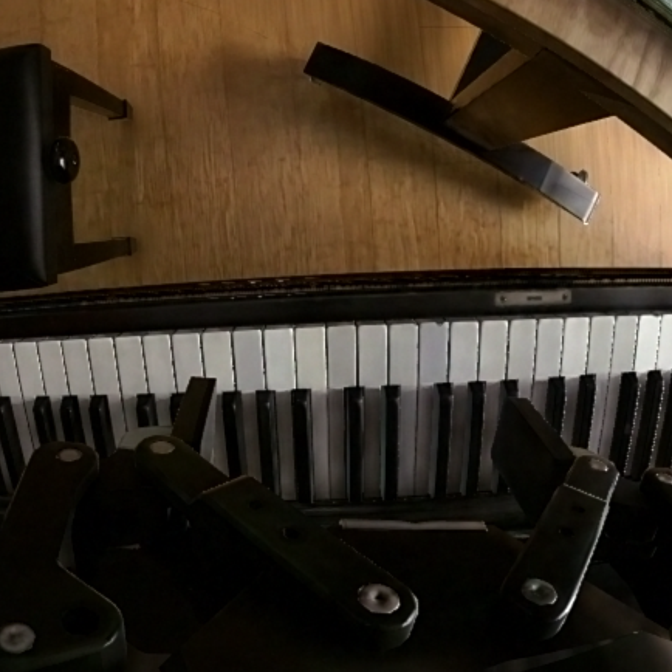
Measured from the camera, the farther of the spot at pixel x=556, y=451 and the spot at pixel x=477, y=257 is the spot at pixel x=477, y=257.
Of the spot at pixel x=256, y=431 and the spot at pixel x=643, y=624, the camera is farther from the spot at pixel x=256, y=431.
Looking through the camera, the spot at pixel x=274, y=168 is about 1118 mm away.
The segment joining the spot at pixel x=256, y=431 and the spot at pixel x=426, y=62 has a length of 942 mm.
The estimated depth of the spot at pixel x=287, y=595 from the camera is 80 mm.
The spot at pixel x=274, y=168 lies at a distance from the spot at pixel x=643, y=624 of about 1124 mm.
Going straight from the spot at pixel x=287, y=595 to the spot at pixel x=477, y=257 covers 1150 mm.
